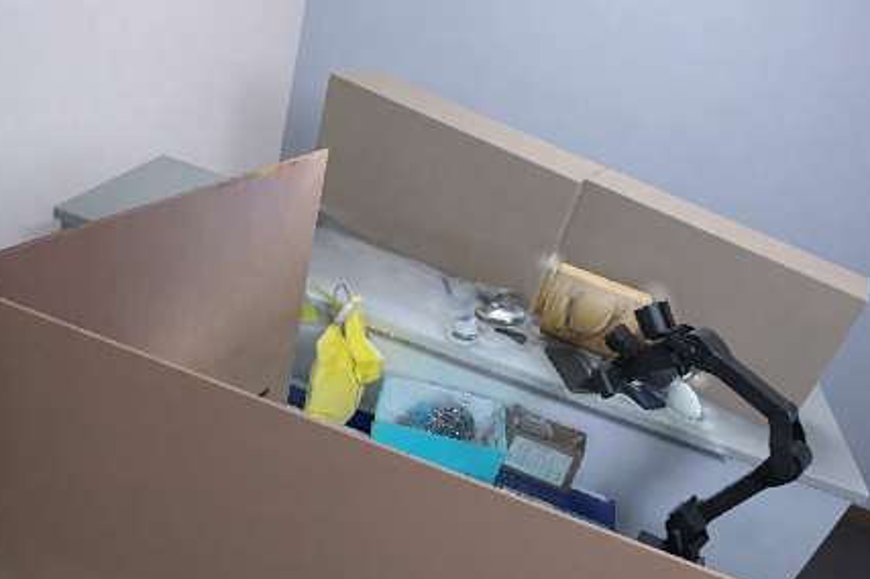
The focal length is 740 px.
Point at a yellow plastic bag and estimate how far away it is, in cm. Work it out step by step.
Pixel: (324, 394)
Endpoints: (318, 345), (371, 380)
Apparent size = sqrt((371 - 318)**2 + (380 - 345)**2) = 64 px
Real size ~ 13.6 cm
Distance = focal length * real size / apparent size = 740 * 13.6 / 64 = 157.2 cm
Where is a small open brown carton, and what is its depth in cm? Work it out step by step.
Pixel: (551, 467)
Endpoints: (529, 479), (552, 421)
Apparent size = sqrt((552 - 529)**2 + (479 - 421)**2) = 62 px
Real size ~ 13.5 cm
Distance = focal length * real size / apparent size = 740 * 13.5 / 62 = 161.1 cm
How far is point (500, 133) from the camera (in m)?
1.811
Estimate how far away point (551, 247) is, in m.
1.731
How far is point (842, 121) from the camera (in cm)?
248.1
